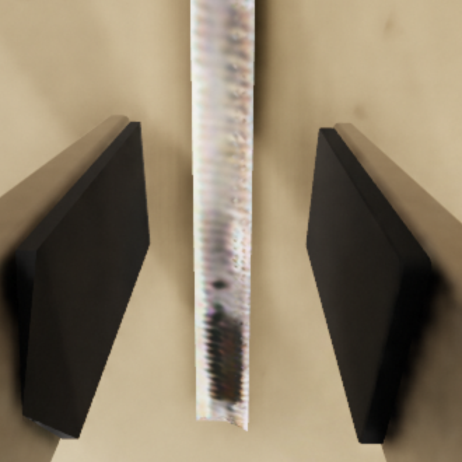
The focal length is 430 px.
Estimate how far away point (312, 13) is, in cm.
9.3
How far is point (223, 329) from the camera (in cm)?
11.1
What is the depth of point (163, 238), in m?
0.111
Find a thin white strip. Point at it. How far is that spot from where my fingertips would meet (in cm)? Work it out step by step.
Where the fingertips would meet: pixel (231, 187), depth ≈ 9.4 cm
Thin white strip: pixel (217, 84), depth ≈ 8.9 cm
Forward = object depth - fingertip depth = 8.9 - 9.4 = -0.5 cm
Right of the fingertips ≈ -0.3 cm
Down from the fingertips ≈ -2.1 cm
Total distance = sqrt(forward^2 + right^2 + down^2) = sqrt((-0.5)^2 + (-0.3)^2 + (-2.1)^2) = 2.2 cm
